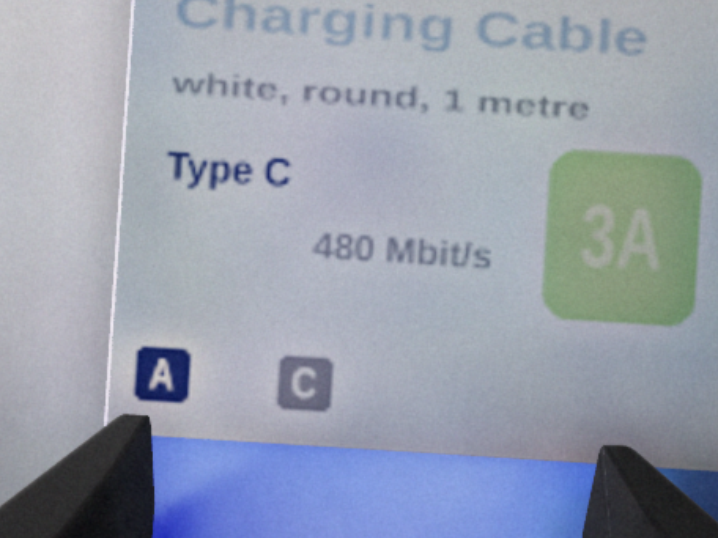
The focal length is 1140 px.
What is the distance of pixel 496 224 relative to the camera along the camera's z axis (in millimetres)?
127

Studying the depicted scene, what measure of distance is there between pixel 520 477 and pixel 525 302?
0.019 m

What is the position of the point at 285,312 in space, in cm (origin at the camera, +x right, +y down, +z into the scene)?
(-0.8, 0.5, 12.8)

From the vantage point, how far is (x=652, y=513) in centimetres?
9.4

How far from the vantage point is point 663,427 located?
0.128m

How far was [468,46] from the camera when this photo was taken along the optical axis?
0.127 meters

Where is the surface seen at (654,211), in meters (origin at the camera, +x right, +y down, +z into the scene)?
(0.033, -0.006, 0.127)

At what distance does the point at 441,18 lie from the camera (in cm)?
12.7

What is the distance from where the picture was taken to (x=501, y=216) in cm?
12.7

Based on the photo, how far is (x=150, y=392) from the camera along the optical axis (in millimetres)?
128

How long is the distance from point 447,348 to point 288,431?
2.0 centimetres

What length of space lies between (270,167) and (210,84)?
0.012 m

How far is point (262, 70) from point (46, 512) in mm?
59

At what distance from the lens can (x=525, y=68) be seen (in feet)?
0.416

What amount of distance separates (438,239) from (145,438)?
1.55 inches

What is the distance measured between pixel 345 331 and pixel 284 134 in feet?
0.076

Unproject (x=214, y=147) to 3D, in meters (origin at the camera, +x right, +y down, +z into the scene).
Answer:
(-0.016, -0.014, 0.127)

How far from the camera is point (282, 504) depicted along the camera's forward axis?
0.124 m
